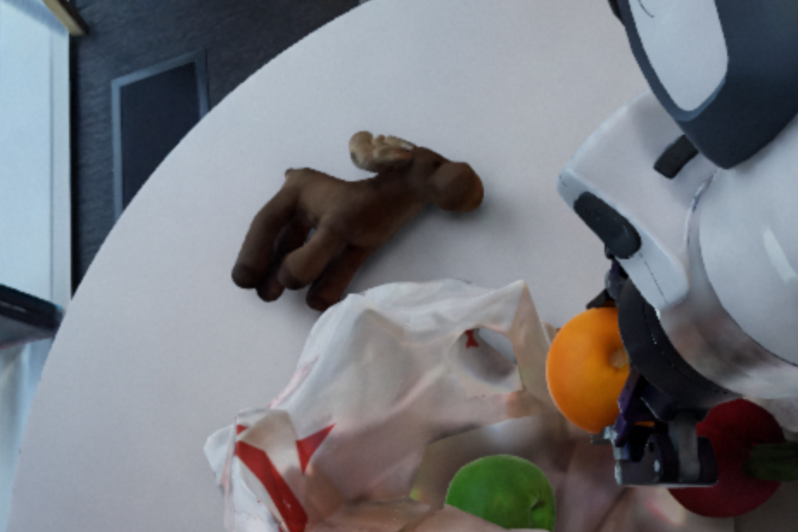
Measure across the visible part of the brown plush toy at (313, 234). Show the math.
Real span ~ 19.9 cm
Opposite edges: (238, 286), (436, 152)
Span in the image = sqrt((436 - 238)**2 + (286 - 152)**2) = 239 px
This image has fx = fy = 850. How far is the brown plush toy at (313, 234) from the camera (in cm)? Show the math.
Distance from the camera = focal length * real span / span in the image = 850 * 19.9 / 239 = 70.8 cm
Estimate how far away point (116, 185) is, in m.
1.869
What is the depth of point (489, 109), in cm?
73.6
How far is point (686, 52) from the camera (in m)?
0.250
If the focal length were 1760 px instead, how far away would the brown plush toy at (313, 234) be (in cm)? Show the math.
Distance from the camera = focal length * real span / span in the image = 1760 * 19.9 / 239 = 146.5 cm
